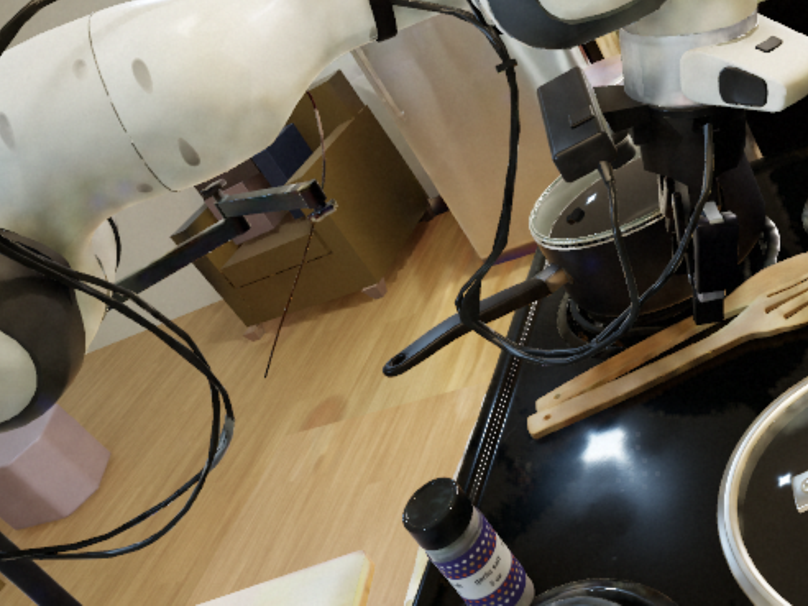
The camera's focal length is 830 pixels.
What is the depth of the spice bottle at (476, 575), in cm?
56.6
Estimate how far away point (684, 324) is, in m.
0.742
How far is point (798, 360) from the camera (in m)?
0.644
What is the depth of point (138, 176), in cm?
47.0
